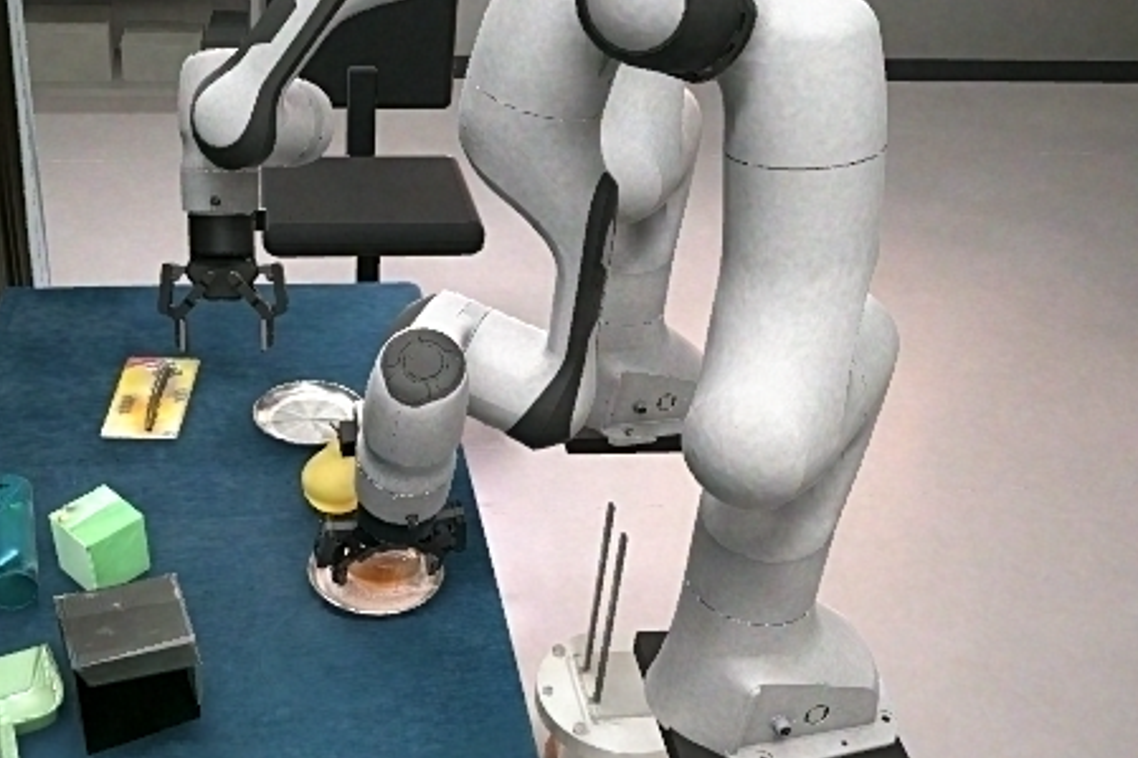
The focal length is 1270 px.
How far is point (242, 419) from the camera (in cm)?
153.9
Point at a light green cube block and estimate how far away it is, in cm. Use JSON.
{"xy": [115, 541], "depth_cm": 124.5}
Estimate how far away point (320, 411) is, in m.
1.558
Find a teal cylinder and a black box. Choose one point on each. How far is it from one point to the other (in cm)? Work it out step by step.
Teal cylinder: pixel (6, 548), depth ≈ 124.3 cm
Black box: pixel (120, 642), depth ≈ 106.4 cm
Difference in the image plane ≈ 16.5 cm
Depth difference = 124.3 − 106.4 = 17.9 cm
Distance = √(difference in the image plane² + depth difference²) = √(16.5² + 17.9²) = 24.3 cm
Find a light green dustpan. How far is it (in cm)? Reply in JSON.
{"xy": [24, 683], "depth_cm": 115.5}
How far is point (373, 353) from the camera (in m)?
1.687
